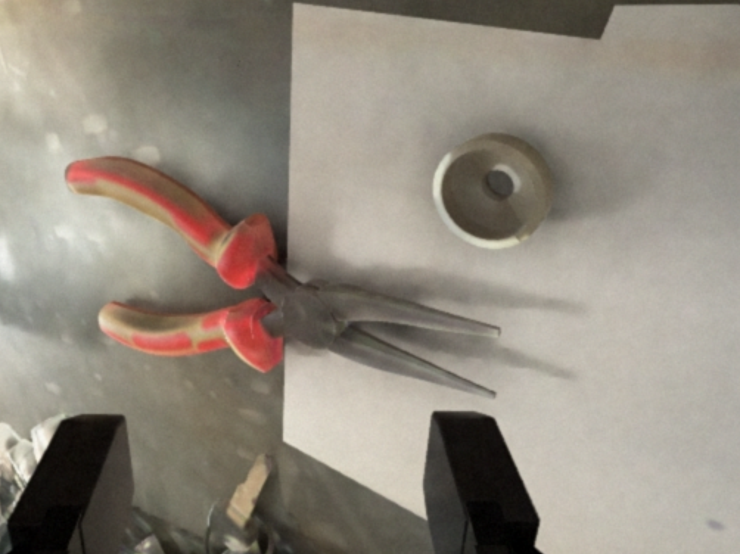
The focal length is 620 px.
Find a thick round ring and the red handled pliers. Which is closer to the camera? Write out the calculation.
Thick round ring: at (481, 221), depth ≈ 14.0 cm
Red handled pliers: at (326, 307), depth ≈ 16.6 cm
Depths: 14.0 < 16.6
Answer: thick round ring
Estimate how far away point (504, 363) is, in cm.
15.5
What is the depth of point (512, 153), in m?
0.12
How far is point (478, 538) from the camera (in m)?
0.07
